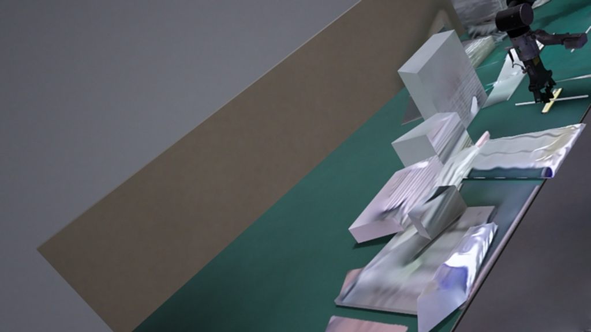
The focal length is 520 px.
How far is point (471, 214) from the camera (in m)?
1.230
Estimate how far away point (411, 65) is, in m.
1.591
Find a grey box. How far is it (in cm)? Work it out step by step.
Pixel: (449, 200)
Edges: (416, 228), (458, 190)
Size in pixels = sqrt((458 - 416)^2 + (228 - 190)^2) = 57 px
Actual size: about 13.6 cm
Depth = focal length * actual size / size in pixels = 520 * 13.6 / 57 = 124.1 cm
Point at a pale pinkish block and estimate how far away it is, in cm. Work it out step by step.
Pixel: (404, 196)
Edges: (366, 240), (437, 155)
Size in pixels = sqrt((437 - 366)^2 + (240 - 155)^2) = 111 px
Actual size: about 31.6 cm
Depth = focal length * actual size / size in pixels = 520 * 31.6 / 111 = 148.0 cm
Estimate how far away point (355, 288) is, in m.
1.243
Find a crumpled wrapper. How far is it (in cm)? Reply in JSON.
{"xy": [465, 266], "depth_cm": 105.4}
